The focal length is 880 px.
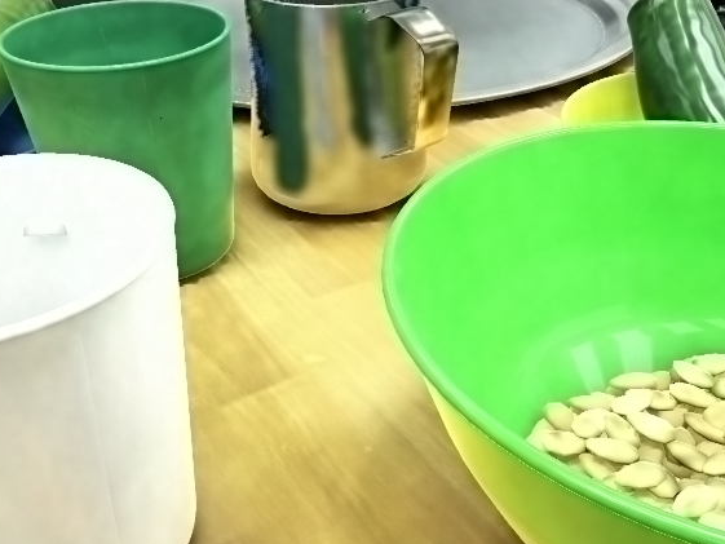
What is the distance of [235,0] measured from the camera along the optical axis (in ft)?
2.019

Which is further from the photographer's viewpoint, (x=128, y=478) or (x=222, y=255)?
(x=222, y=255)

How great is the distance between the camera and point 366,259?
0.325 meters

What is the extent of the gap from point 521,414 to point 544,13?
40.6cm

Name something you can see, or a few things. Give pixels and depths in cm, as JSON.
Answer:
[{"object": "green pepper", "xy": [677, 88], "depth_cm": 31.0}, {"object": "metal pitcher", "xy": [381, 104], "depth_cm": 32.6}]

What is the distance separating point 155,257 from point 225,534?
0.087 metres

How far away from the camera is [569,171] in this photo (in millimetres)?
250

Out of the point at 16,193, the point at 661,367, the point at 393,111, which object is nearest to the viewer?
the point at 16,193

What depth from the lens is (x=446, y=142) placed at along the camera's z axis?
0.410 metres

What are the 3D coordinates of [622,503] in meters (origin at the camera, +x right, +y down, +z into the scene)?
(0.038, 0.034, 0.133)

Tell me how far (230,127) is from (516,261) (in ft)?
0.380

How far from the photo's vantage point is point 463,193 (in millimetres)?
230

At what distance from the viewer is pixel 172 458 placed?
0.191 meters

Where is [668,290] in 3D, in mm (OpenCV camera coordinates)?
(90, 5, 259)

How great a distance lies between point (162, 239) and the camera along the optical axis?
16.7cm

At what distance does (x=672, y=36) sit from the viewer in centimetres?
31.9

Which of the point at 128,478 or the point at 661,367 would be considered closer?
the point at 128,478

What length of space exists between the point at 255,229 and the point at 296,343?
7.6cm
